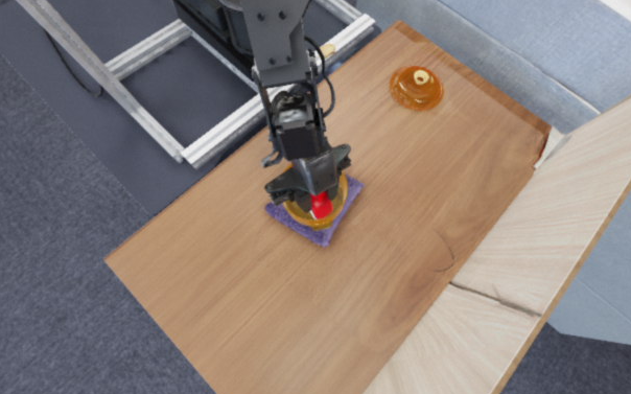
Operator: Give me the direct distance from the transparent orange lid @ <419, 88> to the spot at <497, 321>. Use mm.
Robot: Best guess: 360 mm.
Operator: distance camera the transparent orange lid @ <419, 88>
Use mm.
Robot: It's roughly 437 mm from the lens.
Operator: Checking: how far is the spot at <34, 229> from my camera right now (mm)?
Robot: About 1119 mm from the camera.
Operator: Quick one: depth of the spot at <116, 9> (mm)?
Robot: Looks like 544 mm.
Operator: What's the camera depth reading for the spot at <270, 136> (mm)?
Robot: The depth is 221 mm.
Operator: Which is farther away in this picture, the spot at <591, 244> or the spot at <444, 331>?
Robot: The spot at <444, 331> is farther.
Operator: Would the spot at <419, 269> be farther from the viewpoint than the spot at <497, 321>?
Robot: Yes.
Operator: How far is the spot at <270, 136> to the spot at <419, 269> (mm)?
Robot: That's roughly 257 mm.
